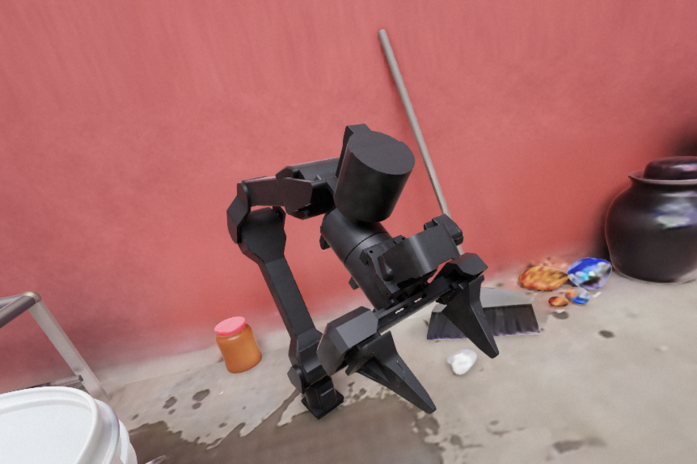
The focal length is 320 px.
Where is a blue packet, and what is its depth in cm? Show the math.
Position in the image: (590, 275)
Edges: (589, 257), (589, 289)
Size in pixels = 289 − 257 = 32 px
Real size ≈ 8.8 cm
Depth = focal length × real size / size in pixels = 320 × 8.8 / 32 = 88.0 cm
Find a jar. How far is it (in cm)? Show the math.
Position in the image: (236, 343)
Edges: (228, 318), (247, 370)
Size in pixels = √((247 − 228)² + (370 − 318)²) = 55 px
Real size ≈ 13.2 cm
Depth = focal length × real size / size in pixels = 320 × 13.2 / 55 = 76.8 cm
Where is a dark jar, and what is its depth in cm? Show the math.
Position in the image: (663, 200)
Edges: (669, 157), (669, 283)
Size in pixels = 283 − 157 = 126 px
Real size ≈ 32.9 cm
Depth = focal length × real size / size in pixels = 320 × 32.9 / 126 = 83.6 cm
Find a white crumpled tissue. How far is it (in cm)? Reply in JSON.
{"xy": [462, 363], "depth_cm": 68.5}
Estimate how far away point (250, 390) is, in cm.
71.5
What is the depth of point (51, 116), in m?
0.664
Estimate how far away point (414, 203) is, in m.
0.882
